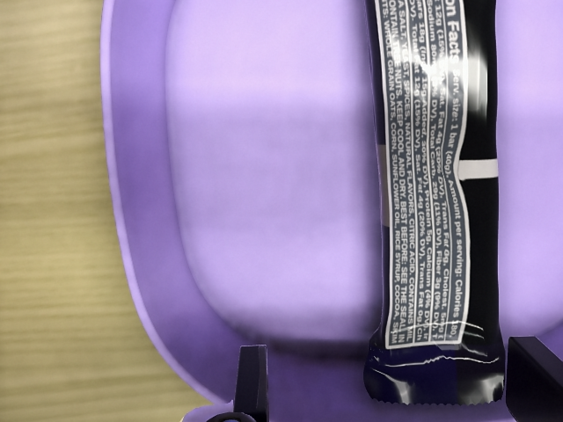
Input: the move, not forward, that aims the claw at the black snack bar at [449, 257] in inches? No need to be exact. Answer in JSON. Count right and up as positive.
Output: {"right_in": 1, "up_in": 1}
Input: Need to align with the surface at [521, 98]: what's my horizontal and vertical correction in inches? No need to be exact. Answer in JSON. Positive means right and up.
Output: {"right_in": 2, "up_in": 3}
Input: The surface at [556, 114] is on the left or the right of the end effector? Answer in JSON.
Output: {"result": "right"}
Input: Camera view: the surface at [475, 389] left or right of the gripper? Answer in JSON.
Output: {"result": "right"}
